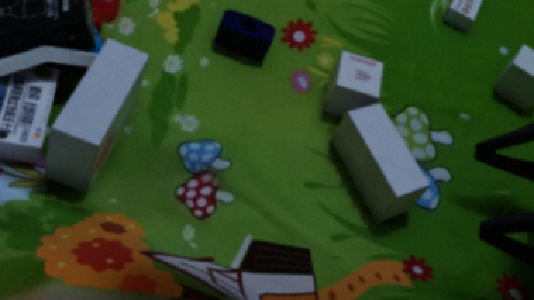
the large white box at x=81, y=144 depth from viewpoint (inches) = 16.8
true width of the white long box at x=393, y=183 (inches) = 2.1
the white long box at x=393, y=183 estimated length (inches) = 3.7
